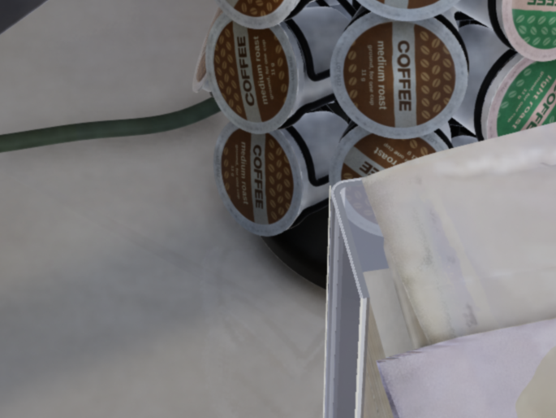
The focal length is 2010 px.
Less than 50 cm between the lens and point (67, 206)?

no

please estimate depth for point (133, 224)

87.6 cm

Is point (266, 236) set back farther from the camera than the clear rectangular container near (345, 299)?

yes

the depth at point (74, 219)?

87.7 cm

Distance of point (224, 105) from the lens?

79.0 cm

